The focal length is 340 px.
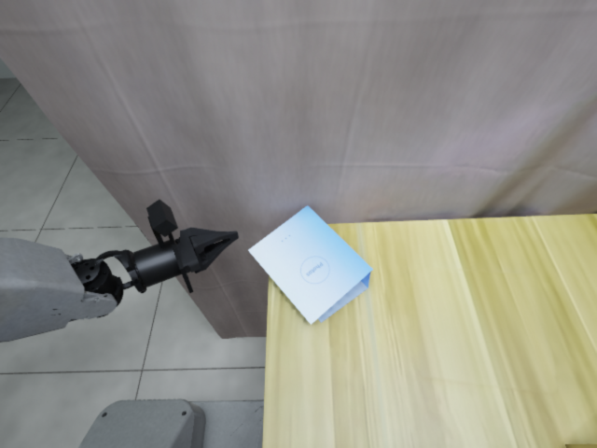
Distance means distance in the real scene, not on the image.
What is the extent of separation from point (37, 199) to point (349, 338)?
5.762 ft

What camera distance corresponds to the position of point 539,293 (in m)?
0.506

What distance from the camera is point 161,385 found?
3.735 feet

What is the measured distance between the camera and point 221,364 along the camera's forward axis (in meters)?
1.170

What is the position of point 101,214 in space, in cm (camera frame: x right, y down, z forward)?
(-89.9, -4.5, 155.4)

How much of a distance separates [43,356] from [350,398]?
4.139 ft

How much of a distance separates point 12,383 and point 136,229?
673 millimetres

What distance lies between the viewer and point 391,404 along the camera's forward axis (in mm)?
431

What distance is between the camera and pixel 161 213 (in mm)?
452

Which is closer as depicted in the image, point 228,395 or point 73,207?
point 228,395

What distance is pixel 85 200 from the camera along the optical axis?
5.263ft

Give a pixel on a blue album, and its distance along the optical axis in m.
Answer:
(320, 268), 0.504 m

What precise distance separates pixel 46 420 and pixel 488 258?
136.6 centimetres

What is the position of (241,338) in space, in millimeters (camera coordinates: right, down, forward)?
(-205, 408, 1218)

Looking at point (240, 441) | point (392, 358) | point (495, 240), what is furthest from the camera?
point (240, 441)

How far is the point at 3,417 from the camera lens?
3.614 feet

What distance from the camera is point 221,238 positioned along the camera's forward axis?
21.26 inches

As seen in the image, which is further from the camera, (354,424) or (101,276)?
(101,276)
